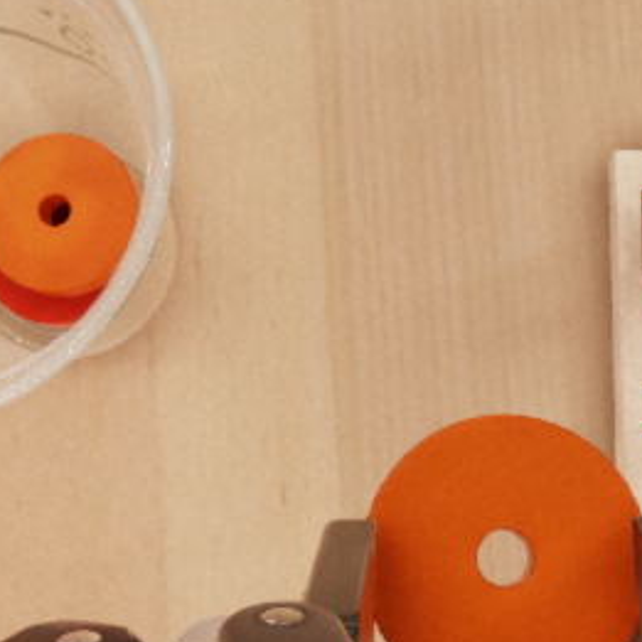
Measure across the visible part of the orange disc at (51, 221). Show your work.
Physical span ~ 3.7 cm
Edges: (25, 287), (85, 138)
Span in the image = sqrt((85 - 25)**2 + (287 - 138)**2) = 161 px
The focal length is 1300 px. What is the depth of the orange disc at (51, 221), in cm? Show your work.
Distance from the camera = focal length * physical span / span in the image = 1300 * 3.7 / 161 = 29.9 cm
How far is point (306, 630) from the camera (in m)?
0.12
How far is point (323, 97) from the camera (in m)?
0.32
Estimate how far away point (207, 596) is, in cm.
30.7
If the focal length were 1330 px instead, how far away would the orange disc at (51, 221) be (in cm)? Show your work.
Distance from the camera = focal length * physical span / span in the image = 1330 * 3.7 / 161 = 30.6 cm
